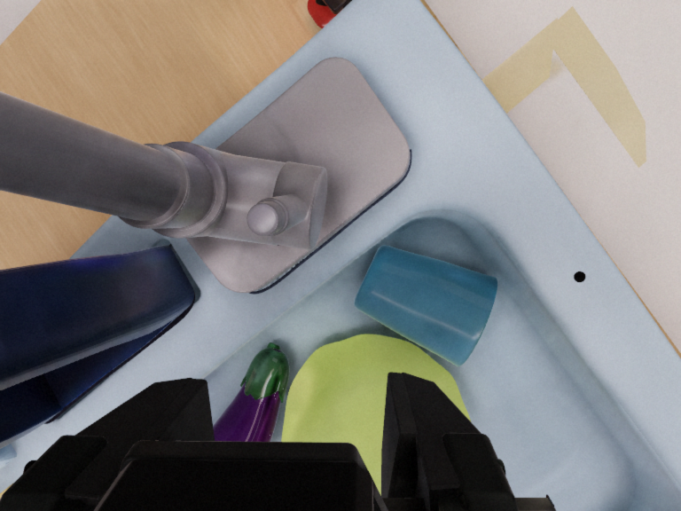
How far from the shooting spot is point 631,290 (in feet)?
0.534

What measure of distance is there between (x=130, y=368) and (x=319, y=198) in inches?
4.04

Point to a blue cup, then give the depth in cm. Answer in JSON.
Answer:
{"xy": [441, 312], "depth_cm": 18.6}

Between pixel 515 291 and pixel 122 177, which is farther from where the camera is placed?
pixel 515 291

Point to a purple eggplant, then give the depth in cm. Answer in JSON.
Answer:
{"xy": [250, 419], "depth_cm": 21.3}

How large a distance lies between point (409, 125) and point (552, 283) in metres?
0.070

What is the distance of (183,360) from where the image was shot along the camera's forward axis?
0.182 metres

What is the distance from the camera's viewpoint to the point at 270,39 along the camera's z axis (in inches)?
11.86

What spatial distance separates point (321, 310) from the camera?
8.90 inches

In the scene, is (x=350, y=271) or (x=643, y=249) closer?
(x=350, y=271)

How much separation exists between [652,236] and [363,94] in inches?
9.29

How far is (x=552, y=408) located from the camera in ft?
0.717

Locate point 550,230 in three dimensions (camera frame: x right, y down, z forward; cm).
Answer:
(6.8, -0.8, 16.3)

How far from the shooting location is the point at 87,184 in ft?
0.313

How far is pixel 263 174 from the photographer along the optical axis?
5.28 inches

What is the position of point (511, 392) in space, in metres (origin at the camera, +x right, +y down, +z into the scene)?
(0.075, 0.060, 0.220)

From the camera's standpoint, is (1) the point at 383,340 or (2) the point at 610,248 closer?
(1) the point at 383,340

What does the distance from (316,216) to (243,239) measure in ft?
0.073

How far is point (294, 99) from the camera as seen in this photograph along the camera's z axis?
160 mm
